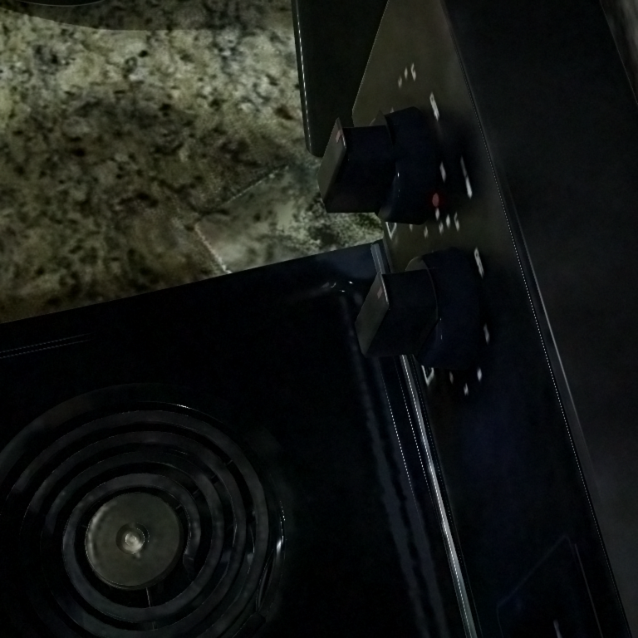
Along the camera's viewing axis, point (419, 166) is 608 millimetres out.
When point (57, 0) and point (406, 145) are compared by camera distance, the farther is point (57, 0).
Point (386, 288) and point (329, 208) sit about 80 millimetres from each other.
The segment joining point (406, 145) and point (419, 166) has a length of 10 millimetres.
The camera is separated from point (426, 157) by 608 millimetres.
